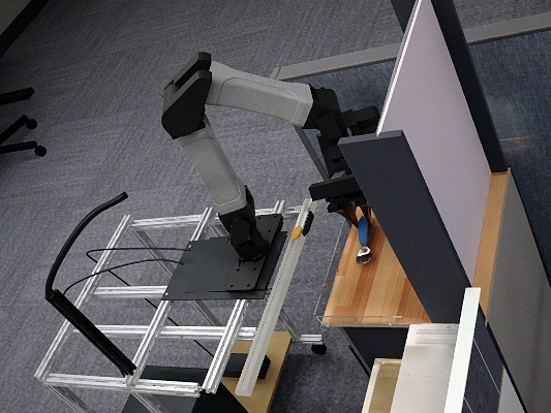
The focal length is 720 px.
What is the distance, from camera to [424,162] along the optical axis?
1.053m

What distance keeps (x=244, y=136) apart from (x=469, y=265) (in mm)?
1864

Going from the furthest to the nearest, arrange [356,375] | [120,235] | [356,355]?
1. [356,375]
2. [120,235]
3. [356,355]

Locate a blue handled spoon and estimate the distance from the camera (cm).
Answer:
(363,240), 137.2 cm

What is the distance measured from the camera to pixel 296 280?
2.270m

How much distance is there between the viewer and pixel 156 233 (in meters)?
2.774

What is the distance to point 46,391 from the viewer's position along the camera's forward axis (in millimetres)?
2428

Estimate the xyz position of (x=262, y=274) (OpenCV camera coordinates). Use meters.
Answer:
(-0.027, 0.135, 1.440)

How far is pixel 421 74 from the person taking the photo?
1.070 metres

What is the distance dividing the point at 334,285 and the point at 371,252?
93 mm

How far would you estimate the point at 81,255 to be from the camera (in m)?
2.901

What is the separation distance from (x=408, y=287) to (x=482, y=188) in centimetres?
22.6

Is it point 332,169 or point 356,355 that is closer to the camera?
point 332,169

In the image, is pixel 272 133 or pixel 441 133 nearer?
pixel 441 133

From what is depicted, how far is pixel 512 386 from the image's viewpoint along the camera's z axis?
126.2cm

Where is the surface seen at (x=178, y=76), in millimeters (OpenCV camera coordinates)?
(-167, -223, 1242)

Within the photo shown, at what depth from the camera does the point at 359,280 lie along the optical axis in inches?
52.29

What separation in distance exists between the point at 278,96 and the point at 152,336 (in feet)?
1.874
